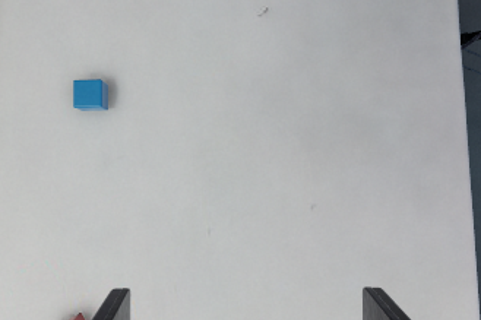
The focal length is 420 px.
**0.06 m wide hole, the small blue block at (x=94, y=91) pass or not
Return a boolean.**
True

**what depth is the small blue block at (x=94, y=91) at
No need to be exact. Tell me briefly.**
Around 0.44 m.

